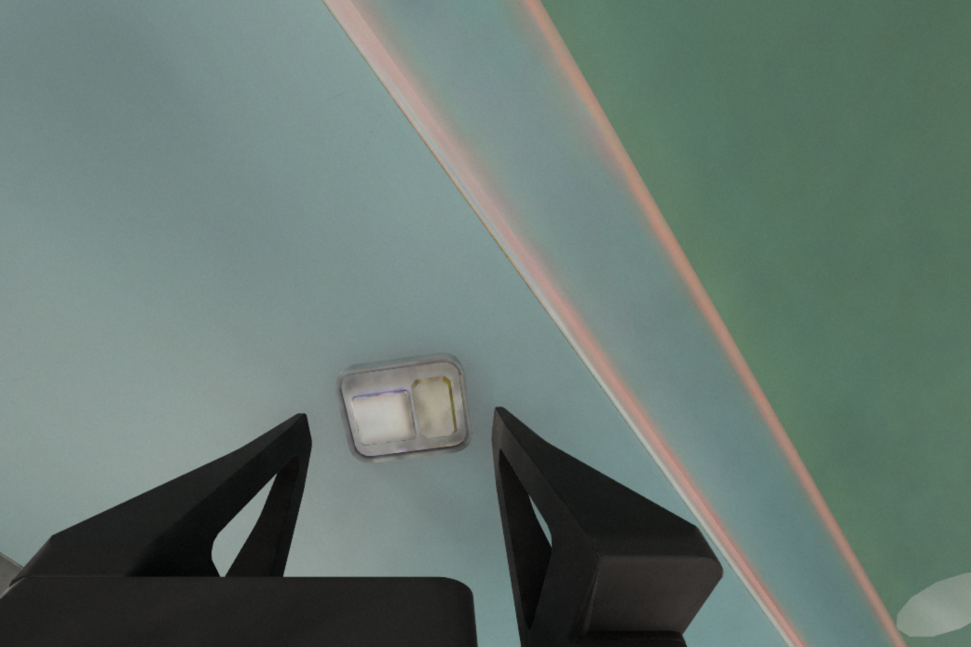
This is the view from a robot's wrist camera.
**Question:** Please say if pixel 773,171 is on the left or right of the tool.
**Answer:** Right.

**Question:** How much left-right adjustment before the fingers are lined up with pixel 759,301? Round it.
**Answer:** Right: 12cm.

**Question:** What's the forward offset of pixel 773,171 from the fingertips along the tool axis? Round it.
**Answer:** Approx. 3cm.

